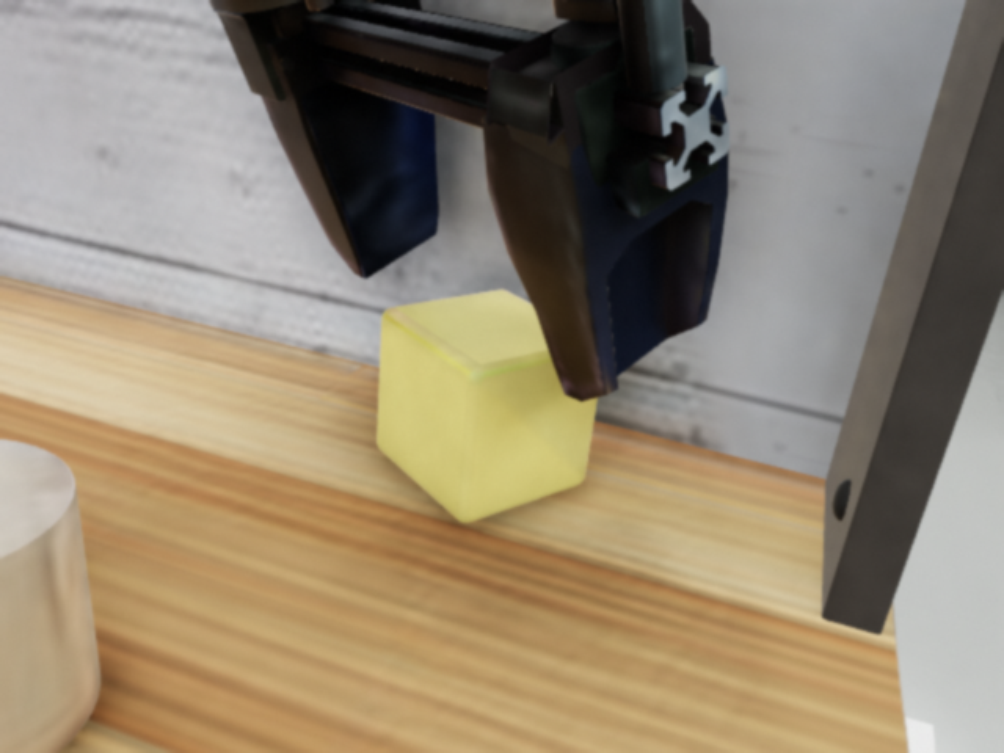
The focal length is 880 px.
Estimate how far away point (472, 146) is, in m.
0.177
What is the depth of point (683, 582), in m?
0.143
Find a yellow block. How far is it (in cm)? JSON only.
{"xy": [443, 418], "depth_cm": 14.8}
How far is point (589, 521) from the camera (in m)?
0.156
